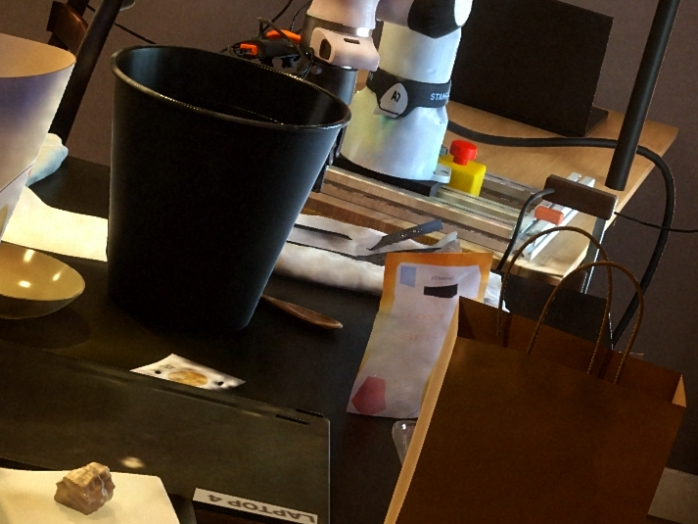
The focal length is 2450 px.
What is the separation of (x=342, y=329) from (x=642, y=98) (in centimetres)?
112.0

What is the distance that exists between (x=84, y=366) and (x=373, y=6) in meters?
0.75

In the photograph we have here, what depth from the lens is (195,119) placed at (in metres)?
2.66

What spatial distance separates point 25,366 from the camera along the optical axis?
98.21 inches

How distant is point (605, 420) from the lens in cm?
213.9

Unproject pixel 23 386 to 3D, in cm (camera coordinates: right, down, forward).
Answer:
(-32.6, 12.4, 244.4)

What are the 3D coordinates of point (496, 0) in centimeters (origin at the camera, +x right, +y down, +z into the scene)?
(24.8, -43.9, 410.8)

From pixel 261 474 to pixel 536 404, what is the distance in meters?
0.36

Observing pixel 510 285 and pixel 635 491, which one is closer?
pixel 635 491

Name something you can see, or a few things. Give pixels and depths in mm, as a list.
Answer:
- black bucket (192,171): 2684 mm
- brown paper bag (573,416): 2143 mm
- white paper napkin (23,227): 2978 mm

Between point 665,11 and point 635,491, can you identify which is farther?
point 665,11

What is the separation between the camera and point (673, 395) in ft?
7.35

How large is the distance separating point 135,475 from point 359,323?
80.2 cm

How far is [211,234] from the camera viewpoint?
2.72 meters

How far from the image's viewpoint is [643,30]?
443.2cm

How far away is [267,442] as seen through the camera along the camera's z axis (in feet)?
8.10

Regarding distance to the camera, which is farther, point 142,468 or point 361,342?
point 361,342

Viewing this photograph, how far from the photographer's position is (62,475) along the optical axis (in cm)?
216.3
